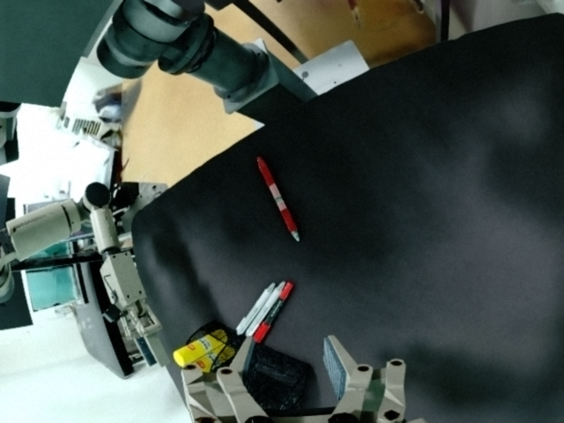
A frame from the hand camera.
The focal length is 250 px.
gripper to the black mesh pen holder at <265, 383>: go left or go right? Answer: left
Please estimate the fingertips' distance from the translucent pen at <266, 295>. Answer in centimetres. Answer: 22.6 cm
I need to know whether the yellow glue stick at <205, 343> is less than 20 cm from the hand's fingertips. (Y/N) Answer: N
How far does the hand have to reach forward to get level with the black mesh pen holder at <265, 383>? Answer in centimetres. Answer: 25.1 cm
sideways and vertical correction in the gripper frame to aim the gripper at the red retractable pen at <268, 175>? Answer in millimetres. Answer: left by 27 mm, then up by 179 mm
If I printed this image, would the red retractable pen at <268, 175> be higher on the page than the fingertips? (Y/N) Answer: Y
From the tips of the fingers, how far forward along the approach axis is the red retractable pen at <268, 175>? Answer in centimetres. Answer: 19.2 cm
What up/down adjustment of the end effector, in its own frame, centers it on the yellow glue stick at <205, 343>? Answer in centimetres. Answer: down by 11.6 cm
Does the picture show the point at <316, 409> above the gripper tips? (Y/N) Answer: N
